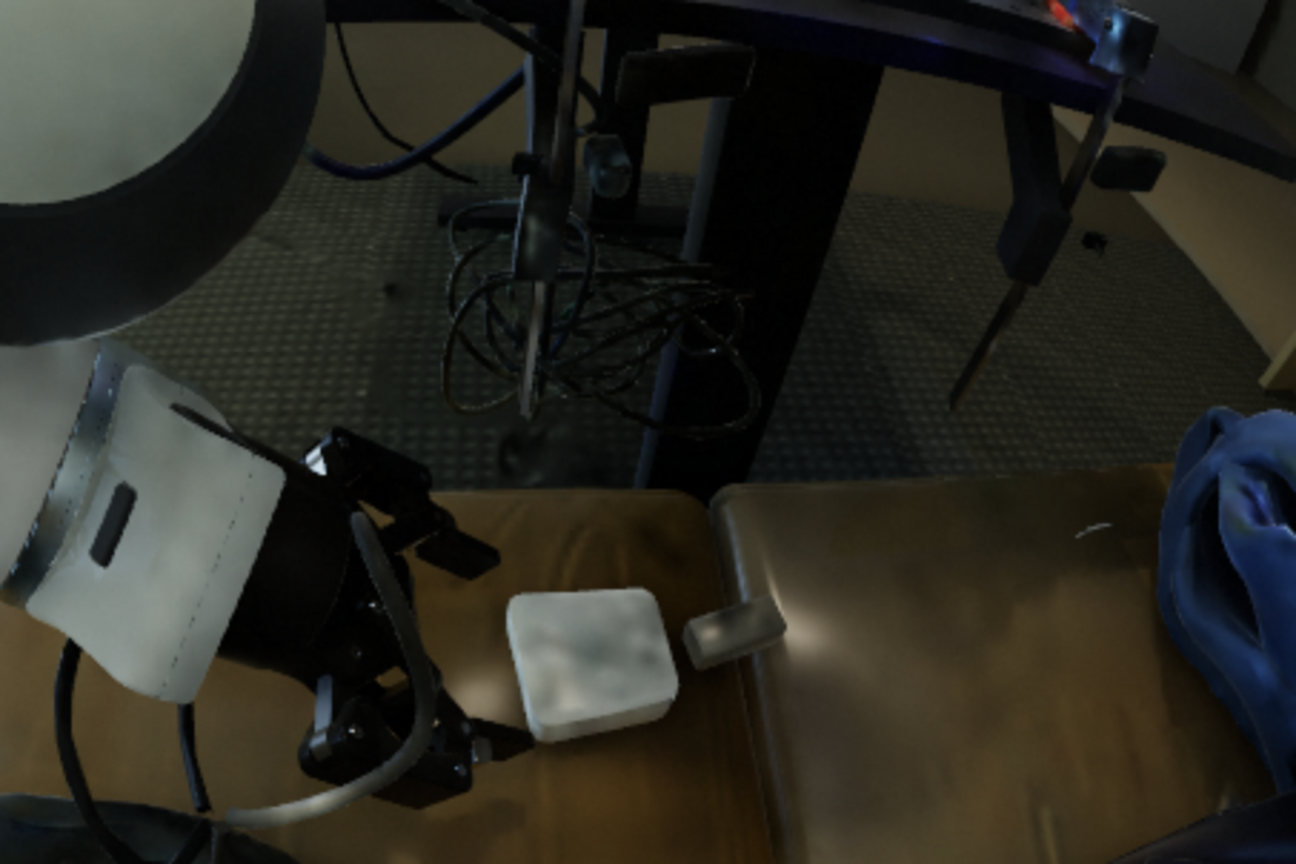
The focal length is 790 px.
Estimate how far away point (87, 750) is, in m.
0.319
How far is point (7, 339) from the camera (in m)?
0.107
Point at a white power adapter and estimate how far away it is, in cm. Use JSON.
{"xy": [613, 633], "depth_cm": 38.0}
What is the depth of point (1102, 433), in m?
1.192
